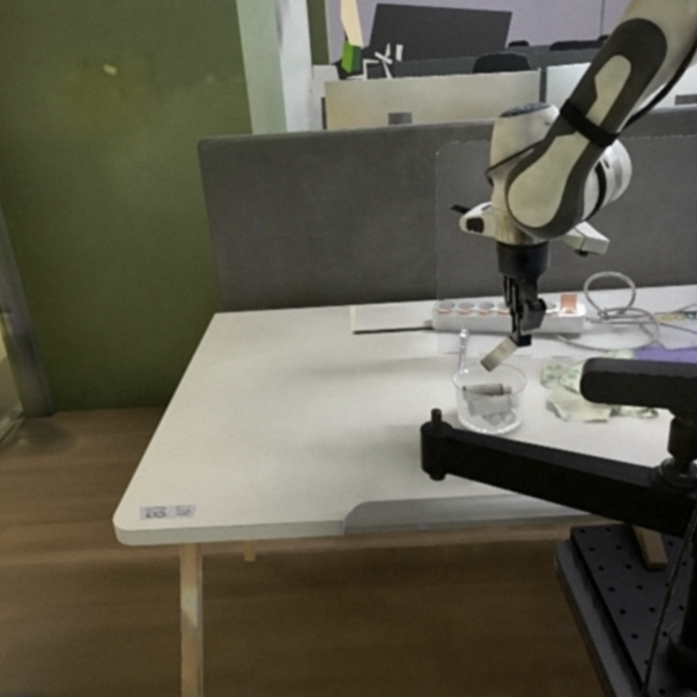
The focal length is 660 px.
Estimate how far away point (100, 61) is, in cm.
216.0
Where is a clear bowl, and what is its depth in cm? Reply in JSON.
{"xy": [502, 419], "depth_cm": 101.7}
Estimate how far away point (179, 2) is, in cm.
209.3
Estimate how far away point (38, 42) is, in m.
2.141
